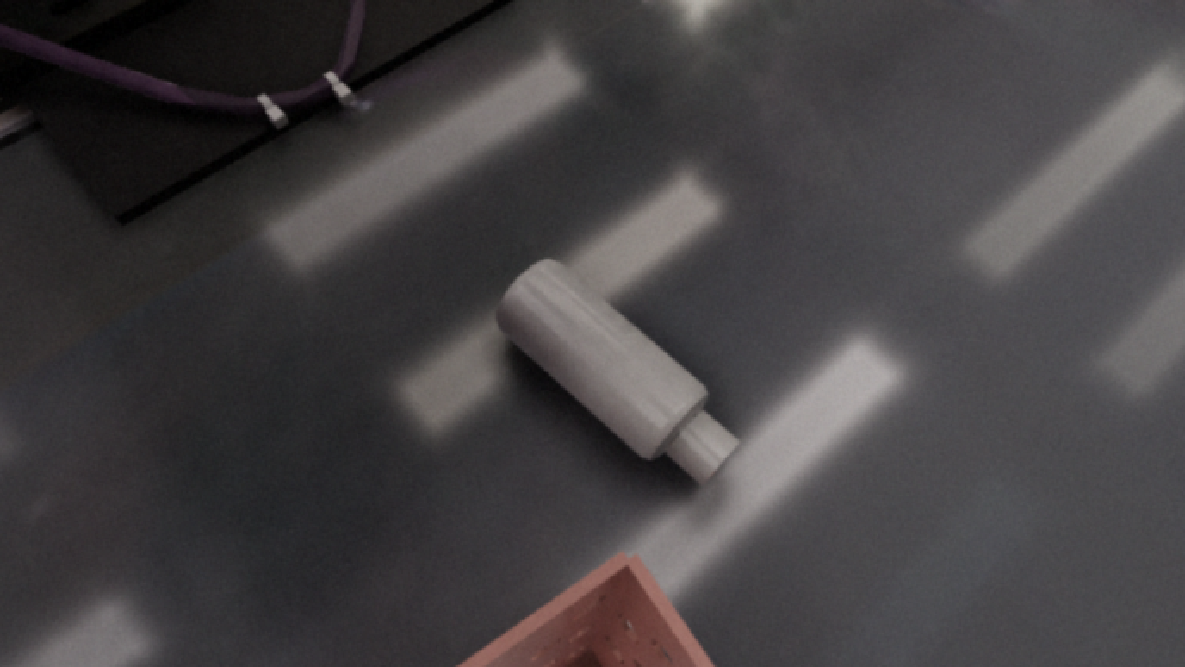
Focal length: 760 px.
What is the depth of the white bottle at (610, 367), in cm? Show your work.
True size ≈ 8.4 cm
Opposite edges: (513, 284), (721, 463)
Size in the image = √((721 − 513)² + (463 − 284)²) = 274 px
Depth = focal length × true size ÷ size in the image = 760 × 8.4 ÷ 274 = 23.3 cm
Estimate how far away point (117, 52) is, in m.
0.289
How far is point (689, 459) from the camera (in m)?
0.230
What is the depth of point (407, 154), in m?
0.288
